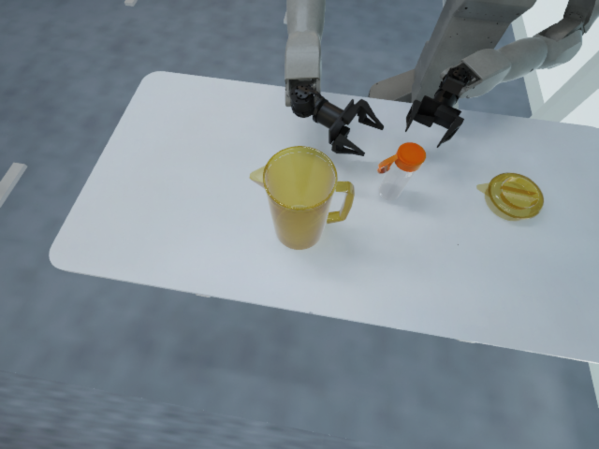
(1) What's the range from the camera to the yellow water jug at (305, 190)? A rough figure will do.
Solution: 76 centimeters
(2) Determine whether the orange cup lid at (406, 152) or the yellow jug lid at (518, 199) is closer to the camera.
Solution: the orange cup lid
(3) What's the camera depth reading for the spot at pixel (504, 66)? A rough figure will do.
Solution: 78 centimeters
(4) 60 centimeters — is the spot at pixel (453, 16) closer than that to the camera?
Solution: no
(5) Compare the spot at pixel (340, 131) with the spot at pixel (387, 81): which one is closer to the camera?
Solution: the spot at pixel (340, 131)
